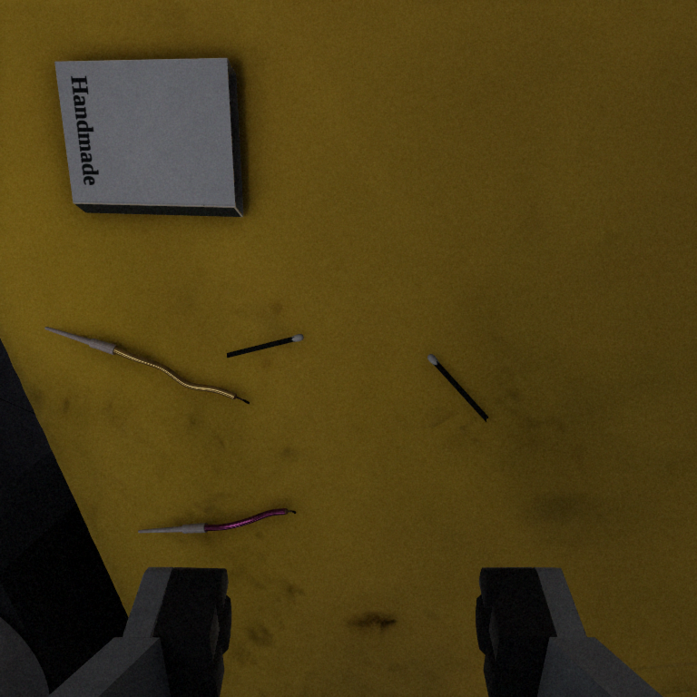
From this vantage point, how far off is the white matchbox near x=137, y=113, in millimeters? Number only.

321

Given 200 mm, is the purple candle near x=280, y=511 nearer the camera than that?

Nope

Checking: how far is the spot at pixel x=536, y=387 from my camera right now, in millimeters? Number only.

335

